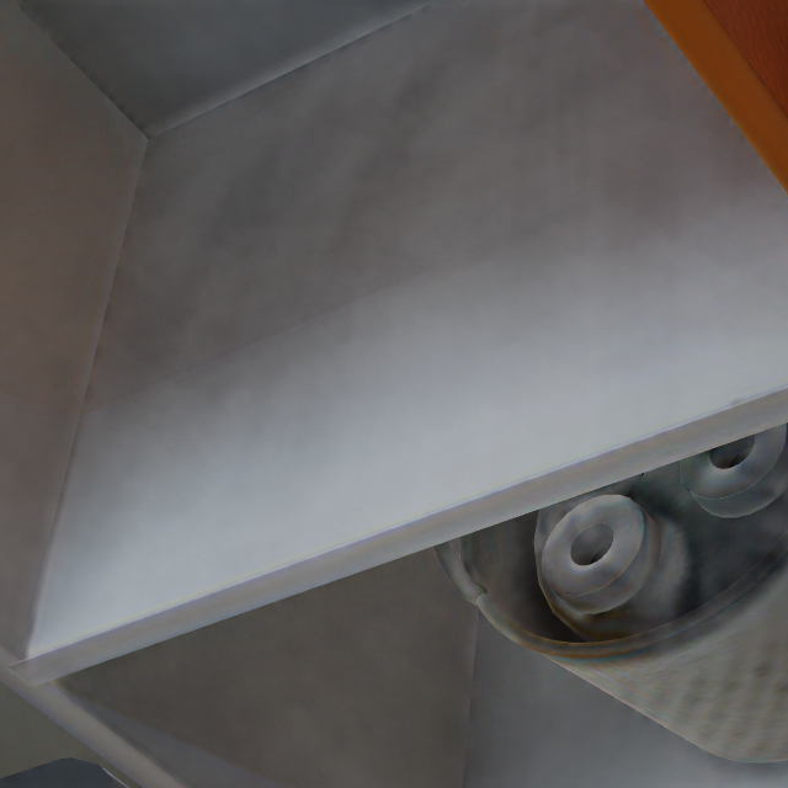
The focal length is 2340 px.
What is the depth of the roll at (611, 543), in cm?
101.7
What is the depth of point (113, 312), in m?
1.047
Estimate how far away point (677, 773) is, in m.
1.104
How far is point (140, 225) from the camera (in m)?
1.080
